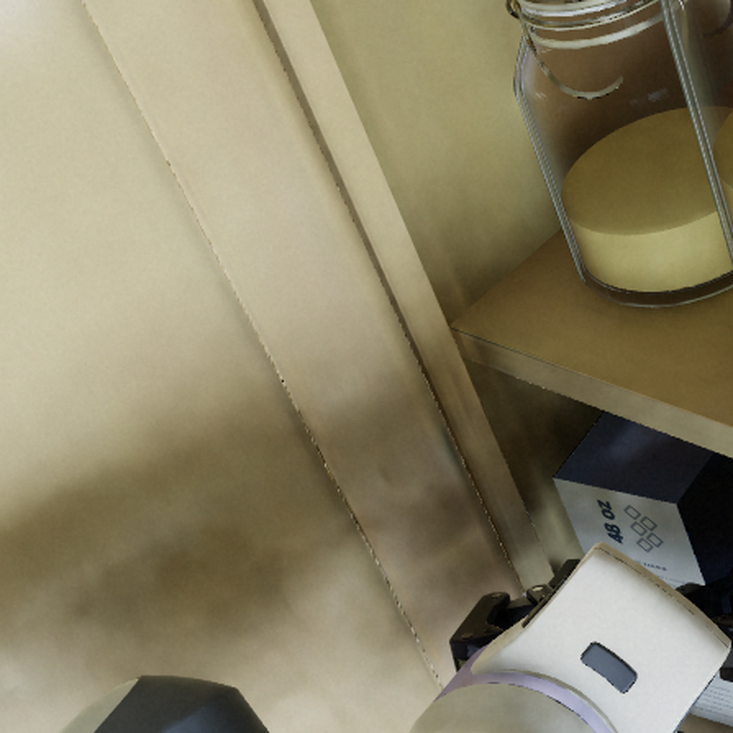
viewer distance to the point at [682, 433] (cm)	74
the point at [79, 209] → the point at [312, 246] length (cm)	10
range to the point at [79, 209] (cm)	71
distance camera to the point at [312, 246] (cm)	75
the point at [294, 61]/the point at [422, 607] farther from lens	point at [422, 607]
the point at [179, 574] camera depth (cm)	80
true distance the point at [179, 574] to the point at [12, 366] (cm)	13
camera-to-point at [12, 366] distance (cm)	73
